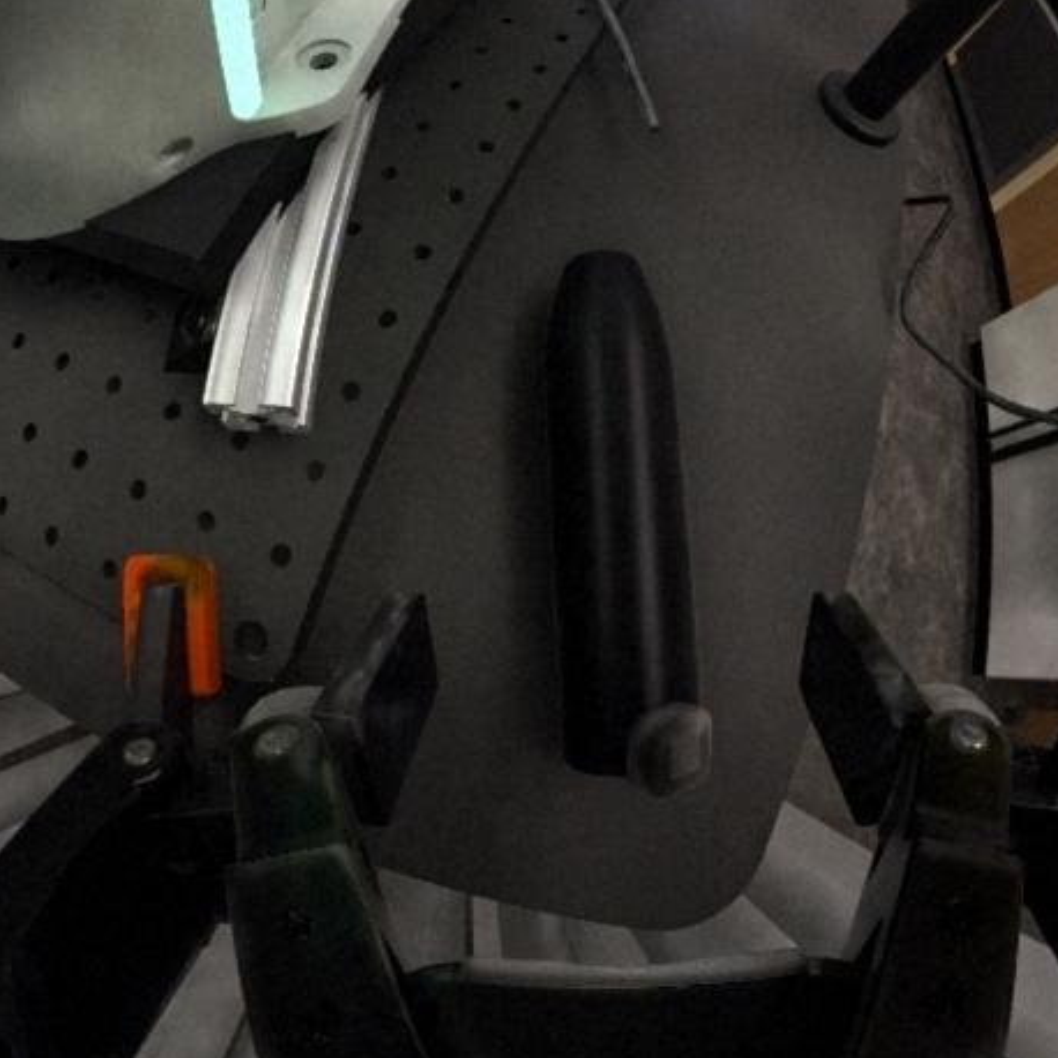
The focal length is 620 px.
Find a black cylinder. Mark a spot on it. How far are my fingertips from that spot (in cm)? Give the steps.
Where the fingertips would meet: pixel (616, 624), depth: about 11.5 cm
Black cylinder: pixel (624, 636), depth: about 15.0 cm
Forward = object depth - fingertip depth = 15.0 - 11.5 = 3.5 cm
Right of the fingertips: about 0.3 cm
Down from the fingertips: about 1.0 cm
Distance = sqrt(forward^2 + right^2 + down^2) = sqrt(3.5^2 + 0.3^2 + 1.0^2) = 3.7 cm
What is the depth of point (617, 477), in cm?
15.8
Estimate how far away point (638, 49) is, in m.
0.24
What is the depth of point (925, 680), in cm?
119.2
